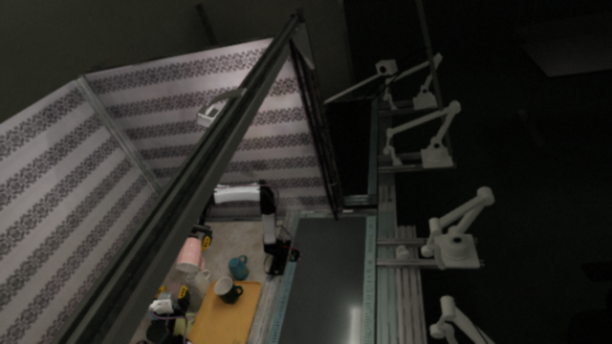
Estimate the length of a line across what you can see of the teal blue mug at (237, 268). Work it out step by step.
Real size ≈ 11.5 cm
Edges: (236, 257), (240, 280)
Size in pixels = √((240 − 236)² + (280 − 257)²) = 23 px
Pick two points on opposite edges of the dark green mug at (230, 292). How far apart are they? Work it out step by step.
Real size ≈ 11.9 cm
Edges: (218, 280), (238, 300)
Size in pixels = √((238 − 218)² + (300 − 280)²) = 28 px
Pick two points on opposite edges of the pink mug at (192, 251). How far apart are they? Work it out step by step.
Real size ≈ 13.1 cm
Edges: (188, 272), (196, 238)
Size in pixels = √((196 − 188)² + (272 − 238)²) = 35 px
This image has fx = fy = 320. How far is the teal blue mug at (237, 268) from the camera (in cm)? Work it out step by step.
Depth = focal length × real size / size in pixels = 320 × 11.5 / 23 = 160.0 cm
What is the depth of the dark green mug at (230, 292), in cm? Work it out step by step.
Depth = focal length × real size / size in pixels = 320 × 11.9 / 28 = 136.0 cm
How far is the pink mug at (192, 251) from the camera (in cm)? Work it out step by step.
Depth = focal length × real size / size in pixels = 320 × 13.1 / 35 = 119.8 cm
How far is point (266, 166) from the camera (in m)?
1.651
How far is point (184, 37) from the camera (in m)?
2.253
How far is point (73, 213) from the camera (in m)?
1.416
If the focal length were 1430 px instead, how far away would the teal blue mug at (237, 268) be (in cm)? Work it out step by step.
Depth = focal length × real size / size in pixels = 1430 × 11.5 / 23 = 715.0 cm
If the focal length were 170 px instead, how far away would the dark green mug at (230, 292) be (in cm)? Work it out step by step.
Depth = focal length × real size / size in pixels = 170 × 11.9 / 28 = 72.2 cm
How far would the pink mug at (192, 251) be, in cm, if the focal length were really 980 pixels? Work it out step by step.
Depth = focal length × real size / size in pixels = 980 × 13.1 / 35 = 366.8 cm
